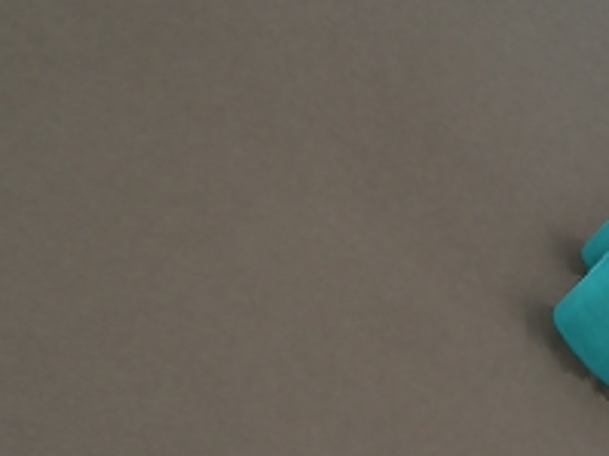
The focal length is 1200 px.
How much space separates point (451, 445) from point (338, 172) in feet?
0.11

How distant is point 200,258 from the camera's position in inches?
4.11

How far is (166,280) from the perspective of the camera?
0.330ft

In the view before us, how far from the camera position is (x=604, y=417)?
11.8 cm

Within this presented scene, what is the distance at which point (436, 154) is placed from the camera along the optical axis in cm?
13.7

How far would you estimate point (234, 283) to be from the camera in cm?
10.4

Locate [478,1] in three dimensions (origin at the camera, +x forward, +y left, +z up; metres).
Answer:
(0.175, -0.026, 0.033)

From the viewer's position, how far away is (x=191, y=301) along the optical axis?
0.10 meters

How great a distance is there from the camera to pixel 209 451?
0.09 metres

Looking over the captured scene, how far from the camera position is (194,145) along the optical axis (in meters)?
0.12

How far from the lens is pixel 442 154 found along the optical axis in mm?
138

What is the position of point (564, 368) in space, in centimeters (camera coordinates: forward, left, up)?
(12.0, -2.6, -1.4)

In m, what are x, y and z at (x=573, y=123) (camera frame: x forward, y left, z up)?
(0.163, -0.037, 0.014)
